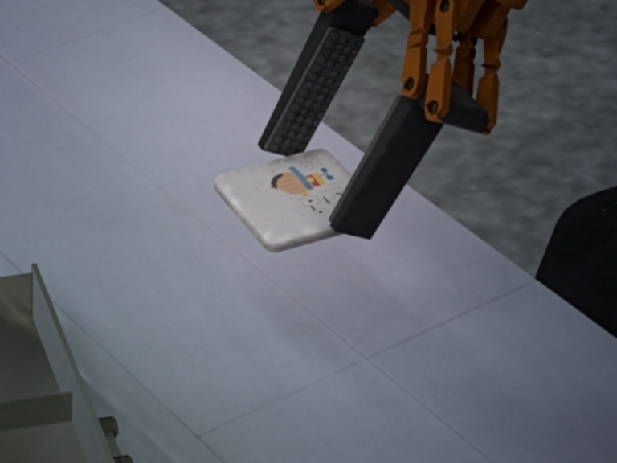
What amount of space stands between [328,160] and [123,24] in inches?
10.43

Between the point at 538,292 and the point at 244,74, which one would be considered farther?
the point at 244,74

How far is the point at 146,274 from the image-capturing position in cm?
103.2

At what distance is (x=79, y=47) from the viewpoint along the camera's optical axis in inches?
46.87

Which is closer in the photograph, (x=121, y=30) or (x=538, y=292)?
(x=538, y=292)

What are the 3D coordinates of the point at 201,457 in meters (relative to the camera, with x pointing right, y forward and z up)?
(-0.045, 0.932, -0.094)

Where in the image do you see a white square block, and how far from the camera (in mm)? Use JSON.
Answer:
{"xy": [303, 191], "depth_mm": 963}

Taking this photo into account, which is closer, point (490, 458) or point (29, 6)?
point (490, 458)

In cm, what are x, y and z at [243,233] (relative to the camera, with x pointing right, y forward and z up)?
(-3.1, 106.0, -0.1)

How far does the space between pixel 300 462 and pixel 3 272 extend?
0.185 metres

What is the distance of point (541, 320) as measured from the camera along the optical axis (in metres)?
1.014

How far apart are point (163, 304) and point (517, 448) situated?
180mm

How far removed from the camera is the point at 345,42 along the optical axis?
967 millimetres

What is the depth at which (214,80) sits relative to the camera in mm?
1168

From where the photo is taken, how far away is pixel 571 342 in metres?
1.001

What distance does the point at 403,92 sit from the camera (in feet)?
2.978

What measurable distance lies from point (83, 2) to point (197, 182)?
183mm

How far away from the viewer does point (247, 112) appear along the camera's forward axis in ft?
3.754
